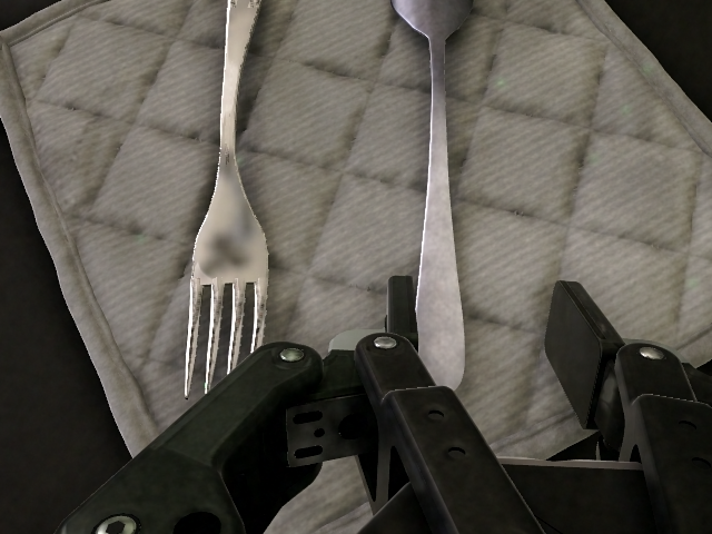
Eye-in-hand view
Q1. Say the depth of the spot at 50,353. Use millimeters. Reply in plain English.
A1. The range from the camera to the spot at 50,353 is 196 mm.

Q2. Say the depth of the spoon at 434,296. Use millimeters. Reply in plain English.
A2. The range from the camera to the spoon at 434,296 is 184 mm.

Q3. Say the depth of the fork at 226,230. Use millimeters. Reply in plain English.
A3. The range from the camera to the fork at 226,230 is 192 mm.

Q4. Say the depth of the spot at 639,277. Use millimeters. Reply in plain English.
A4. The range from the camera to the spot at 639,277 is 187 mm.

